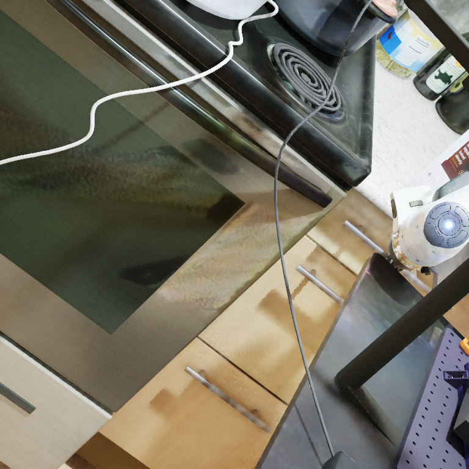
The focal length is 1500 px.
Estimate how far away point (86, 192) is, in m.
2.429
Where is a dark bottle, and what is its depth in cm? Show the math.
Location: (447, 65)
Edges: (427, 64), (448, 87)
Size in pixels = sqrt((448 - 427)**2 + (87 - 64)**2) = 31 px
True size ~ 6.2 cm
Distance = focal length * true size / size in pixels = 1500 * 6.2 / 31 = 300.0 cm
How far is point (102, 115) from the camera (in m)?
2.356
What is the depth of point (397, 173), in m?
2.598
